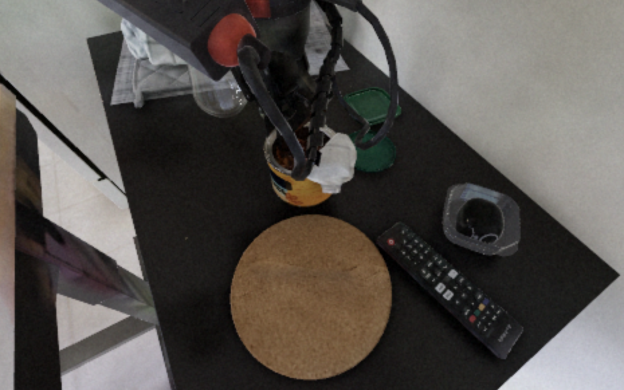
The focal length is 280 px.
Prompt: From the camera, how far is the black remote control at (444, 278) in centimetres?
Response: 30.8 cm

Prompt: I need to know which of the grey quilted pot holder at (177, 74) and point (247, 78) is farther from the camera.
Response: the grey quilted pot holder at (177, 74)

Prompt: Say the depth of the round cork board at (336, 318). Measure in centimetres.
Response: 29.8 cm

Prompt: does point (413, 113) sit further than 63 cm away from the lens
Response: no

Prompt: the depth at point (212, 173) in centimetres?
Response: 42.2 cm

